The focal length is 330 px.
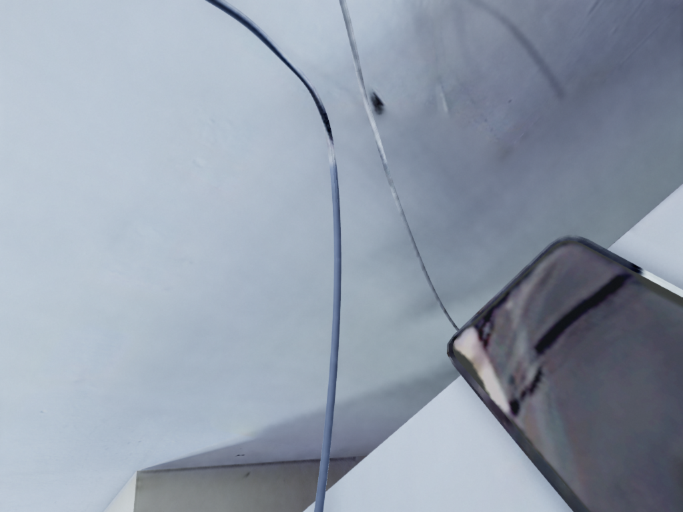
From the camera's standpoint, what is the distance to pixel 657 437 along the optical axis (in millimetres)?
99

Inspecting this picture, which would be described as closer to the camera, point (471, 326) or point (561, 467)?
point (561, 467)

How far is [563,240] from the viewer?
0.134 meters

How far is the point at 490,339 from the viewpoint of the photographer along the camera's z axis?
141 millimetres

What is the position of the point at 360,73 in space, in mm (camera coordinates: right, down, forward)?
(9, -84, 149)

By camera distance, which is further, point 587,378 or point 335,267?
point 335,267

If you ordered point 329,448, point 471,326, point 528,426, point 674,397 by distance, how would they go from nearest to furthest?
point 674,397, point 528,426, point 471,326, point 329,448

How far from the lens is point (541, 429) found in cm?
11.9

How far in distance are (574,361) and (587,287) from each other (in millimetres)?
28

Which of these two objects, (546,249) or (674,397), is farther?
(546,249)

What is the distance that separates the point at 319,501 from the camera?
0.166m

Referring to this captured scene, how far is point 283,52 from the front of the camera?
17.9 centimetres

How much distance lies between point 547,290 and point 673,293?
3.6 cm

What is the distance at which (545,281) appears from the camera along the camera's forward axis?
0.439 ft

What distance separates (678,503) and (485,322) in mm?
73

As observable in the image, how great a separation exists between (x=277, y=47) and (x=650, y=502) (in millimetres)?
237

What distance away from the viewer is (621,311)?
11.4 centimetres

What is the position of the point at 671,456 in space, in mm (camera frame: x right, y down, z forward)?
(97, 59, 96)

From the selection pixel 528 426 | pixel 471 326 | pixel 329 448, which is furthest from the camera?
pixel 329 448

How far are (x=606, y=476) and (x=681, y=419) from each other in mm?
28

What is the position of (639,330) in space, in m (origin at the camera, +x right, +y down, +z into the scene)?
(0.100, 0.025, 0.110)

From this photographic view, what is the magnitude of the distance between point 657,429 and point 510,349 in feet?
0.151

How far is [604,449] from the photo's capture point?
0.106m
